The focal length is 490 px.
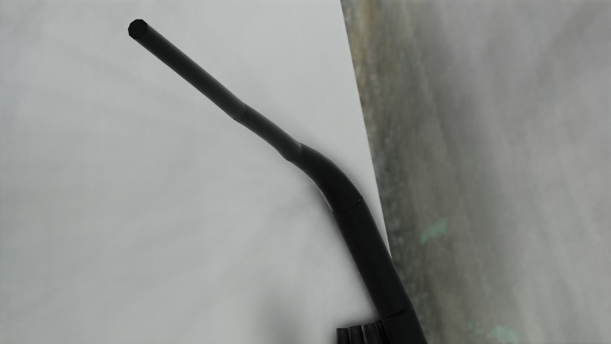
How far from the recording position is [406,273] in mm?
399

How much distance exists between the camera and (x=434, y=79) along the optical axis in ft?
0.829

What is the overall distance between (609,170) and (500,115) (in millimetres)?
60

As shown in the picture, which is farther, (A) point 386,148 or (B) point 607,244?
(A) point 386,148

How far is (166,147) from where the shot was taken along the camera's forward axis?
19.5 cm

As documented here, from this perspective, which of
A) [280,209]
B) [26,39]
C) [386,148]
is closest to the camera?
[280,209]

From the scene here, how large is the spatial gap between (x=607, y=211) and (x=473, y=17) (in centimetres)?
9.6

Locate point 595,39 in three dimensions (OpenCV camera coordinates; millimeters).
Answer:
(75, -34, 126)

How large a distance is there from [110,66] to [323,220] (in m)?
0.111

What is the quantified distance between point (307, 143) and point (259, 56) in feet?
0.145

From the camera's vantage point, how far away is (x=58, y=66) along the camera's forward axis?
20.6 centimetres

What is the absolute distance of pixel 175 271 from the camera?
181 mm

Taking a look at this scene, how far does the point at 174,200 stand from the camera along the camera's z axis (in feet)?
0.618

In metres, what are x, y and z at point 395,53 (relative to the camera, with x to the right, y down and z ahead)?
(0.059, -0.078, 0.318)

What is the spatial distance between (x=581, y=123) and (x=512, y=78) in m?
0.039

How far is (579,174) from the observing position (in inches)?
5.63

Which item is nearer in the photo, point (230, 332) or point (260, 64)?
point (230, 332)

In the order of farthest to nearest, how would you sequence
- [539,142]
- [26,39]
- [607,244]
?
[26,39]
[539,142]
[607,244]

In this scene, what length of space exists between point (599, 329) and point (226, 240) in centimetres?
12.7

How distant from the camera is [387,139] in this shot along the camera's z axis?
0.383 m

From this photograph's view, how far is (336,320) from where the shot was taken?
0.175 meters

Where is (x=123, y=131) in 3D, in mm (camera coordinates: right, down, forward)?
(-74, -17, 197)

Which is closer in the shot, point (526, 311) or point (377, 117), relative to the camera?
point (526, 311)
